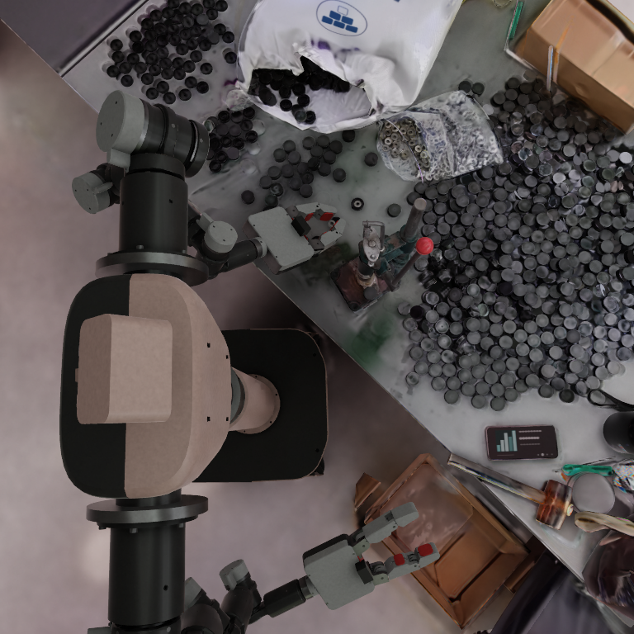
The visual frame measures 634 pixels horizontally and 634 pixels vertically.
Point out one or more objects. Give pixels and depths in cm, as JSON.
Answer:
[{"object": "mallet", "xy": [553, 509], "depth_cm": 133.0}, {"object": "clear plastic bag", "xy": [437, 122], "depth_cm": 149.9}, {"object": "green hand press", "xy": [375, 248], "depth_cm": 120.7}, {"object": "white woven sack", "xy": [406, 53], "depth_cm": 153.0}]

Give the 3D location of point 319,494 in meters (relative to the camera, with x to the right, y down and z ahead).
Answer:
(0.007, 0.631, 2.072)

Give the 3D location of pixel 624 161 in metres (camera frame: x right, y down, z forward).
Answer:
(0.796, -0.403, 1.512)

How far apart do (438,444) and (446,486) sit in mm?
156

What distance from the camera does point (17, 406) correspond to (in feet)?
7.08

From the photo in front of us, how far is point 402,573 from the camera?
1.28 meters

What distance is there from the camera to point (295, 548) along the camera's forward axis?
2043 mm

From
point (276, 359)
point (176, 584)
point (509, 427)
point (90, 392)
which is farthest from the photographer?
point (276, 359)

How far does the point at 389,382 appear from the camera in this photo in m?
1.45

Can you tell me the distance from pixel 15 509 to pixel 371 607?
1.31 metres

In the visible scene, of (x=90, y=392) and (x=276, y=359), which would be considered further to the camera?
(x=276, y=359)

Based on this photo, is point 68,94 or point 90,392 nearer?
point 90,392

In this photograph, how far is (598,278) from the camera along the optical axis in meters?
1.46

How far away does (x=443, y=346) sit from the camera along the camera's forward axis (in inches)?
56.45

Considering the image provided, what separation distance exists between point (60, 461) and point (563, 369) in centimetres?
172.7

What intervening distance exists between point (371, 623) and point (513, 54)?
1840mm

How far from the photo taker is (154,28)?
64.03 inches

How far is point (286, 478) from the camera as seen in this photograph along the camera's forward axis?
1852 mm
